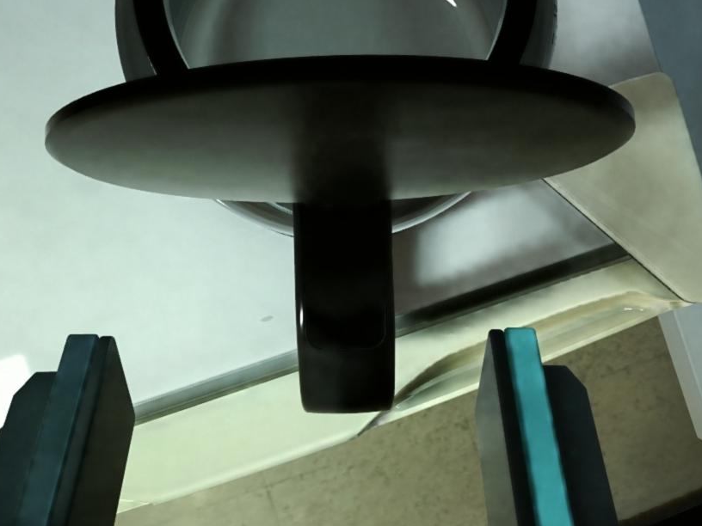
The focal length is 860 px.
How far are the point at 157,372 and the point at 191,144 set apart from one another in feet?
0.867

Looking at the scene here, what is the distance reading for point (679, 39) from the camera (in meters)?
0.535

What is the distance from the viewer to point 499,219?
40.3 centimetres

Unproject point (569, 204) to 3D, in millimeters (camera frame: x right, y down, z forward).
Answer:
(103, -28, 404)

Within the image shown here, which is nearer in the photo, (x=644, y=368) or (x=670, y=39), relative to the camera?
(x=670, y=39)

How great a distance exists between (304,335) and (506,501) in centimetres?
14.0

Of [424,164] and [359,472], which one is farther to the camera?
[359,472]

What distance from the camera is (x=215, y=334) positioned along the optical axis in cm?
40.2

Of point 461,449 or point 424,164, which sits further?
point 461,449

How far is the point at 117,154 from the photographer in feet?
0.538

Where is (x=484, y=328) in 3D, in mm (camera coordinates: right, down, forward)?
(63, 31, 405)

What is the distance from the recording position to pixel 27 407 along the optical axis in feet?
0.403

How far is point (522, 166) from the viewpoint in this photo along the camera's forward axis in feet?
0.617

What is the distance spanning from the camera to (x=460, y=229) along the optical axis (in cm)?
40.3

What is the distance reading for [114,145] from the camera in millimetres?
157

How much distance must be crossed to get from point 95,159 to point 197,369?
0.803 ft

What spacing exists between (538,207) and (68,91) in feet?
0.746
